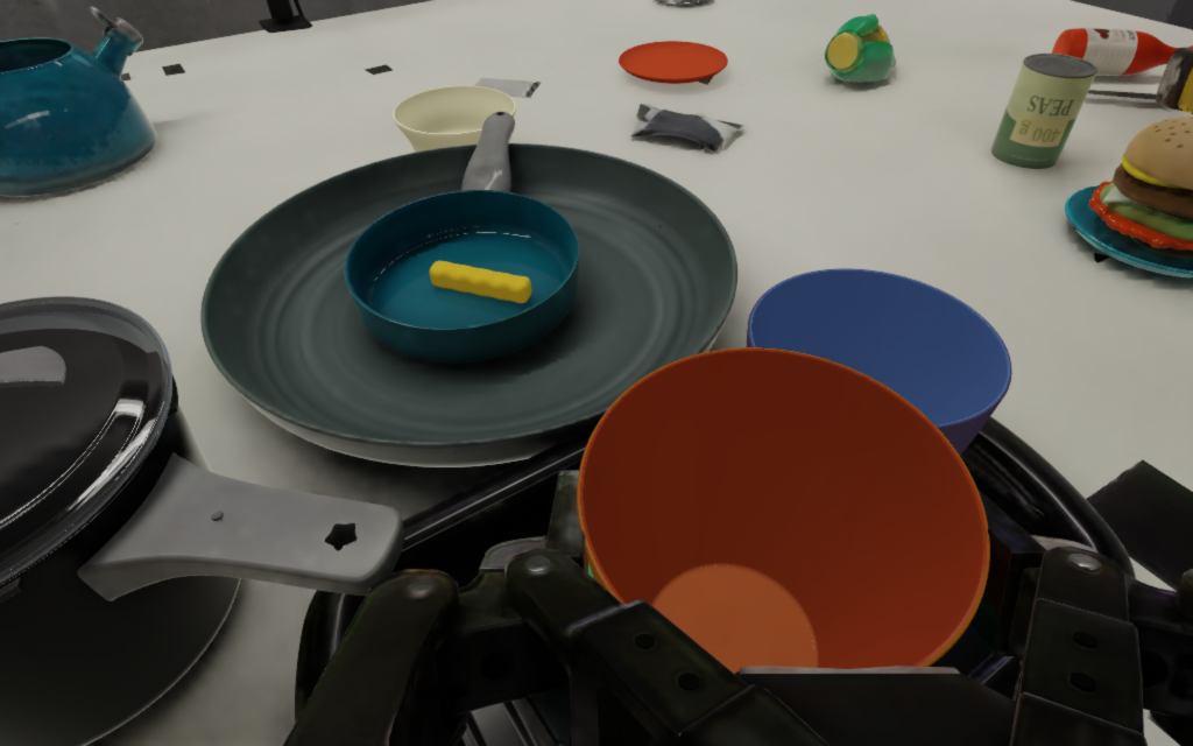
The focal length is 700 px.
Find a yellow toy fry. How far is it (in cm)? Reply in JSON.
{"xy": [467, 280], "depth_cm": 35.3}
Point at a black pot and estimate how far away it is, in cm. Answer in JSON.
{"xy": [177, 540], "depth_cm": 17.9}
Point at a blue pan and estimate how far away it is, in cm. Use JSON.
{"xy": [451, 333], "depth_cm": 30.8}
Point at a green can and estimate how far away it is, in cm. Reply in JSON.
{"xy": [1056, 84], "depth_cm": 44.5}
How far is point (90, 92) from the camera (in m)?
0.469
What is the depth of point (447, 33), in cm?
71.4
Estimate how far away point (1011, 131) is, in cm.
47.6
